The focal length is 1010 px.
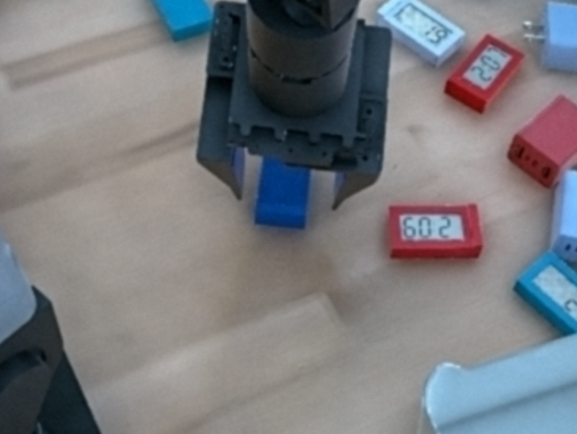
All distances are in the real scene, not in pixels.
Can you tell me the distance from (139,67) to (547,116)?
0.967 feet

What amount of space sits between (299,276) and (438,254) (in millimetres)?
93

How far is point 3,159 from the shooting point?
698mm

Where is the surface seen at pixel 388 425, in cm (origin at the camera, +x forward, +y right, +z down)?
(60.5, 6.0, 12.5)

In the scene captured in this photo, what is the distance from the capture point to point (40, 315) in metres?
0.439

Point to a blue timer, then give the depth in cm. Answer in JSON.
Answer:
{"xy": [546, 282], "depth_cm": 64.8}

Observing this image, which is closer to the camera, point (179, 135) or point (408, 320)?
point (408, 320)

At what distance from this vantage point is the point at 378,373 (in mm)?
624

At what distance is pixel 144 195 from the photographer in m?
0.687

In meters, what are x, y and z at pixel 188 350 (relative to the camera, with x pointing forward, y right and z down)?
(0.627, -0.061, 0.082)

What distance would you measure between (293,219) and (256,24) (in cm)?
19.1

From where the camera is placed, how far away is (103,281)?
25.62 inches

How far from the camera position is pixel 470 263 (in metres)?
0.669

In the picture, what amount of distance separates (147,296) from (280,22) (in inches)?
8.85

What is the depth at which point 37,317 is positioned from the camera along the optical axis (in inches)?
17.23

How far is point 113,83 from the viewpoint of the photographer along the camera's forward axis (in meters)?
0.738

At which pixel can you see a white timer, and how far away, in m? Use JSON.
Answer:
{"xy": [405, 10], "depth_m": 0.774}
